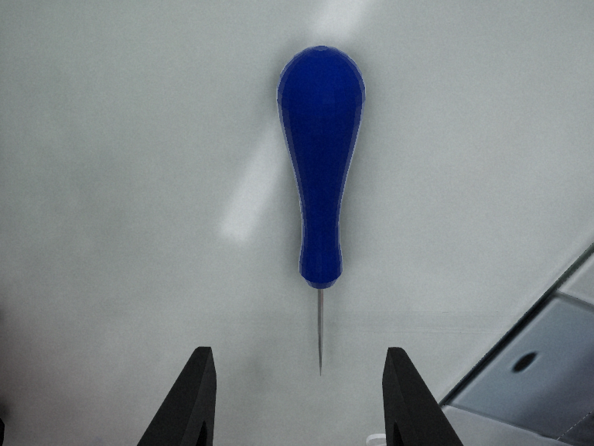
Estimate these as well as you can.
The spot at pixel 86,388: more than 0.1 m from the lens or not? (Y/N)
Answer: Y
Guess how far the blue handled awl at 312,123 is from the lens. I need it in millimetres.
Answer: 119 mm
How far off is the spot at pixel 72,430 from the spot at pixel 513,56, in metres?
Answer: 0.212 m
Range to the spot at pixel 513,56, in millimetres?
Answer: 131 mm
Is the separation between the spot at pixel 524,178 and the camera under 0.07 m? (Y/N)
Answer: N
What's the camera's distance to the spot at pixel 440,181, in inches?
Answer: 6.0 in
